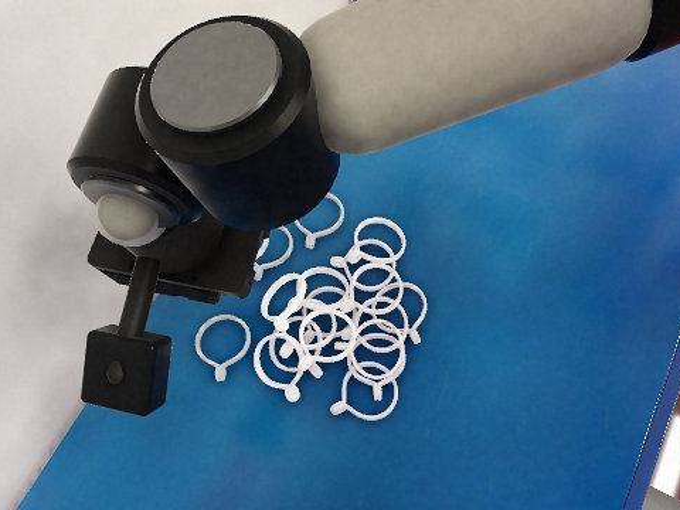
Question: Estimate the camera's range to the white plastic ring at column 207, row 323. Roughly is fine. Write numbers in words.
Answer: forty-eight centimetres

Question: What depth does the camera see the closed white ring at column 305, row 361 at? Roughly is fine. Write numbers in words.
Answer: forty-three centimetres

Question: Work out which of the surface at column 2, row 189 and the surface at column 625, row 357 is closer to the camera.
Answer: the surface at column 2, row 189

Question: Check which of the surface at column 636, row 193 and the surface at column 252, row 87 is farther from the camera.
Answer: the surface at column 636, row 193

